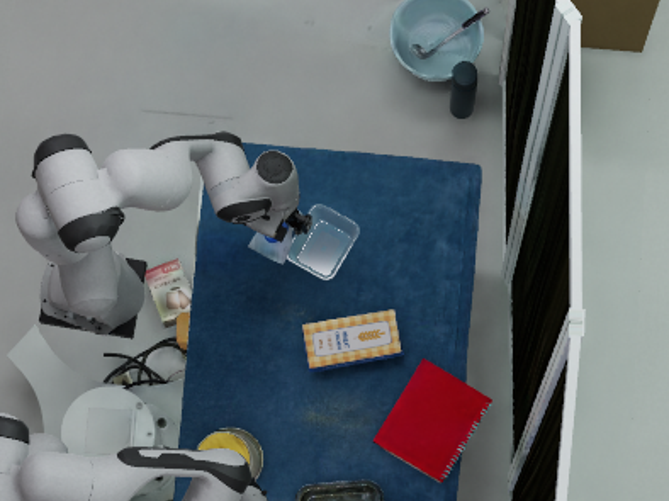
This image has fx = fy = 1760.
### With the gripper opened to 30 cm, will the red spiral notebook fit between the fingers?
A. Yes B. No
A

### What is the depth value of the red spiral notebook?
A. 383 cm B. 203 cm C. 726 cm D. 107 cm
A

